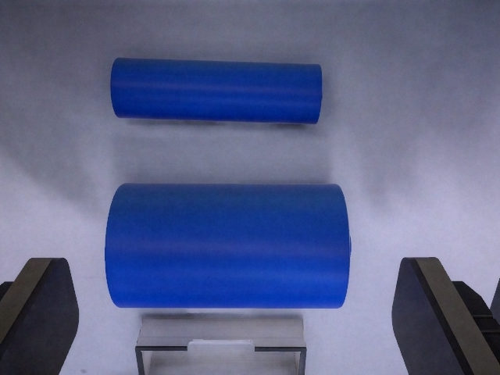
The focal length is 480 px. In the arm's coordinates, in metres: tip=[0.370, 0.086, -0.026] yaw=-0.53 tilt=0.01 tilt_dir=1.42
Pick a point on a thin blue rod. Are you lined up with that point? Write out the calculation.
Thin blue rod: pixel (146, 83)
Spot straight below the gripper: (238, 211)
Offset right in the picture ≈ -0.020 m
Offset up in the picture ≈ 0.043 m
Picture right, in the arm's axes = (cos(yaw), sin(yaw)) = (cos(-0.53), sin(-0.53)) = (0.863, -0.506)
Picture up, in the arm's axes = (-sin(yaw), cos(yaw)) = (0.506, 0.863)
Move = offset right × picture right + offset up × picture up = -0.020 × (0.863, -0.506) + 0.043 × (0.506, 0.863) = (0.004, 0.047) m
Goal = tip + move = (0.370, 0.086) + (0.004, 0.047) = (0.374, 0.133) m
Length of the move = √(0.004² + 0.047²) = 0.047 m
Lined up (within 0.02 m)? 0.047 ≥ 0.02, so no
